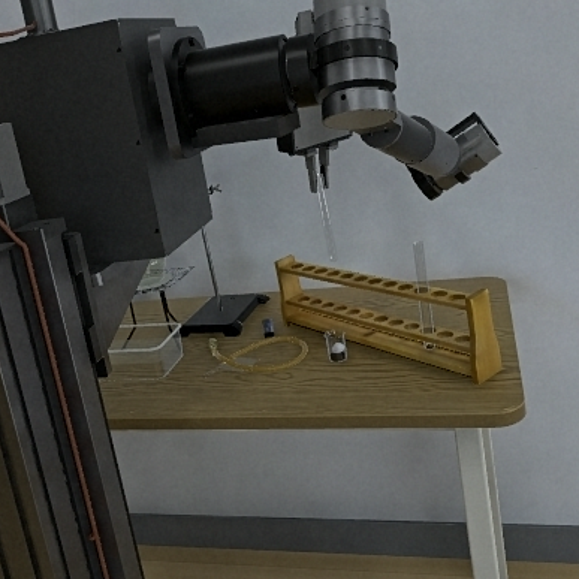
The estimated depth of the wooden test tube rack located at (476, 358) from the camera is 1.18m.
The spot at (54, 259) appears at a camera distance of 0.76m.
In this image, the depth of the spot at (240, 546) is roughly 2.09m.
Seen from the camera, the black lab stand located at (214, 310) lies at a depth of 1.66m.
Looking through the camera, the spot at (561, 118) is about 1.52m away.
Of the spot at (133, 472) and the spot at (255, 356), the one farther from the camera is the spot at (133, 472).
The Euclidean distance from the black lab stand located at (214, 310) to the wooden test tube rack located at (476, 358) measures 0.67m.
